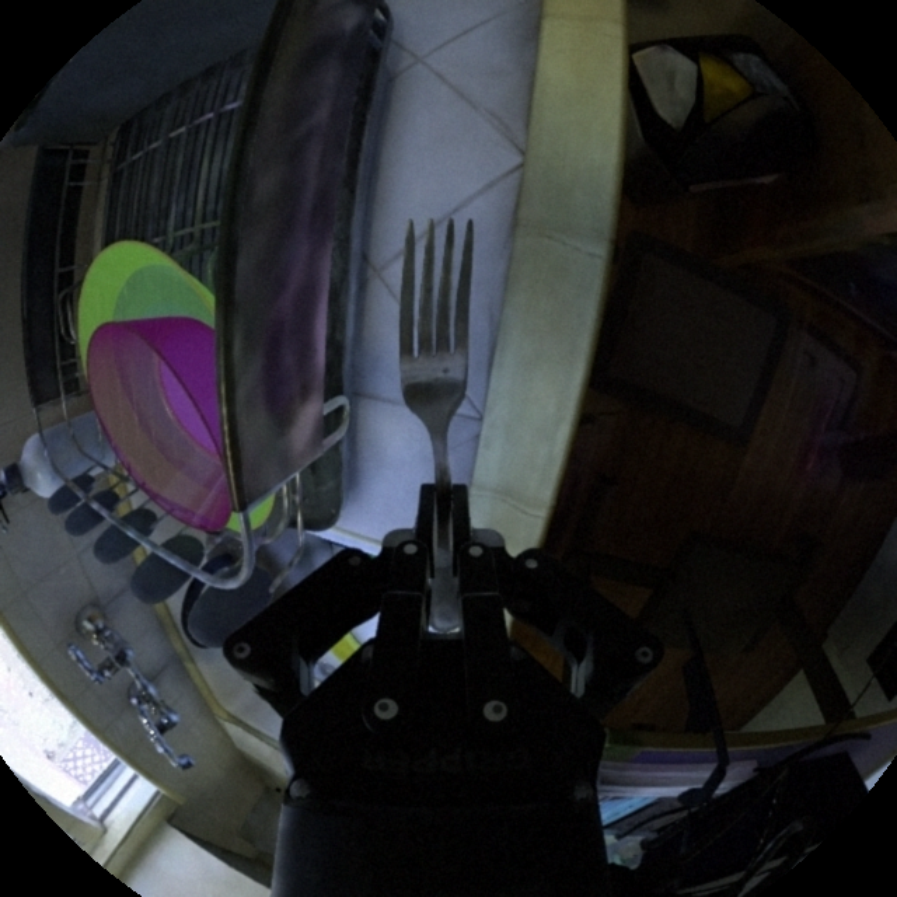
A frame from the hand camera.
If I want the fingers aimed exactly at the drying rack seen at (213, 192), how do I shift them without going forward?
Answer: Roughly 16.0 centimeters to the left and 16.5 centimeters up.
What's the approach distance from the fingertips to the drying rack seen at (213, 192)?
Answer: Looks like 11.2 centimeters.
